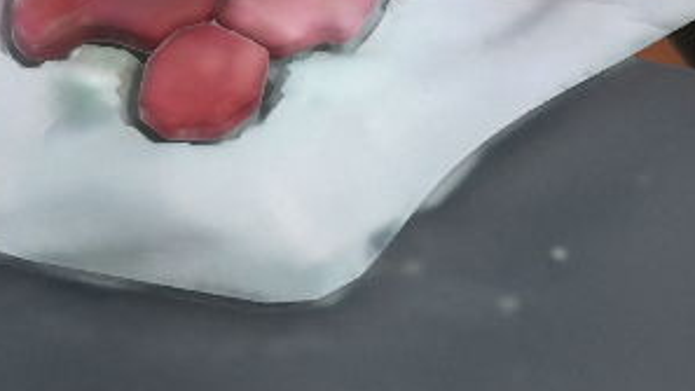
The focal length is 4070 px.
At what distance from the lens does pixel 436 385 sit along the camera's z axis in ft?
2.37

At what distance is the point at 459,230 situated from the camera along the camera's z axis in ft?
2.44

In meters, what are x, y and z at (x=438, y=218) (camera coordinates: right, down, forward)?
(0.017, 0.004, 0.746)

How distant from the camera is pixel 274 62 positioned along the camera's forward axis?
0.76m

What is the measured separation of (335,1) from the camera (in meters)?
0.76

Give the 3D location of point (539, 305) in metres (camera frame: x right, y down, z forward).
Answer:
(0.035, 0.020, 0.734)

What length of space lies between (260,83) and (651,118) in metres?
0.07

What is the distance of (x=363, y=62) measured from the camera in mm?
755

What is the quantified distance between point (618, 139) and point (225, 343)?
87 mm

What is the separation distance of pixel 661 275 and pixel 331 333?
61mm

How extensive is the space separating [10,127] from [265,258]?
53 millimetres

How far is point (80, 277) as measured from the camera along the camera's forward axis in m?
0.74

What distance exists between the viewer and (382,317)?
732 mm

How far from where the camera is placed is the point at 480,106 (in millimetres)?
759

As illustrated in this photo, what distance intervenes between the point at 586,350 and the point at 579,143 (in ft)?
0.16

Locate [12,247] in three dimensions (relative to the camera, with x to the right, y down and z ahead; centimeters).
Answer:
(-6.0, 0.9, 73.8)

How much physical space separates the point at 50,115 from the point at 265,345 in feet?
0.20

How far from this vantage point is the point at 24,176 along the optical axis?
2.433 ft
